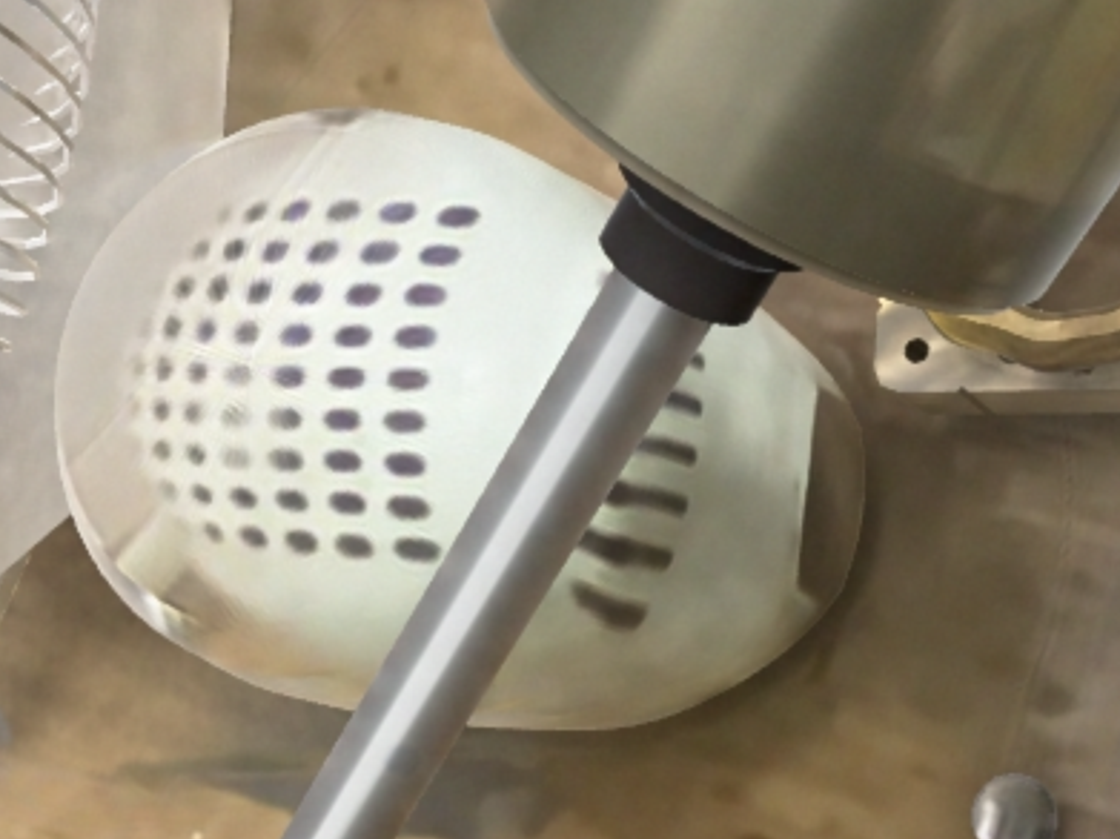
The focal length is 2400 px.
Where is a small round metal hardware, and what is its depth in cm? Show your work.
Position in the image: (1009, 814)
Edge pixels: (971, 816), (1056, 816)
Apparent span = 1056 - 971 = 85 px
True span ≈ 1.5 cm
Distance from the camera = focal length × true span / apparent span = 2400 × 1.5 / 85 = 42.4 cm
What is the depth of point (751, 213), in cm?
14.1
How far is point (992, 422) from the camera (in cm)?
46.6
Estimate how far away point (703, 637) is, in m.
0.432
